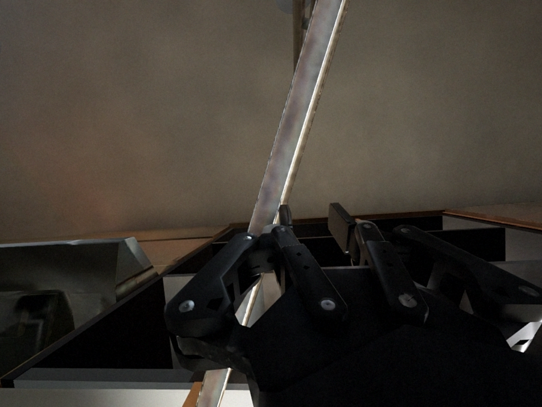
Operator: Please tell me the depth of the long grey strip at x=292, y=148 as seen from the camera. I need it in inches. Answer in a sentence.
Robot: I'd estimate 5.9in.
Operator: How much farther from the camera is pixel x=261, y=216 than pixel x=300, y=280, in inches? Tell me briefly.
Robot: Looks like 3.0in.
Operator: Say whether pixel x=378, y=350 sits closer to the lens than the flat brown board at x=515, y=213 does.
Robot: Yes
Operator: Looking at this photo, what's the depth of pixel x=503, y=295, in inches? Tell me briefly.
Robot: 3.0in.
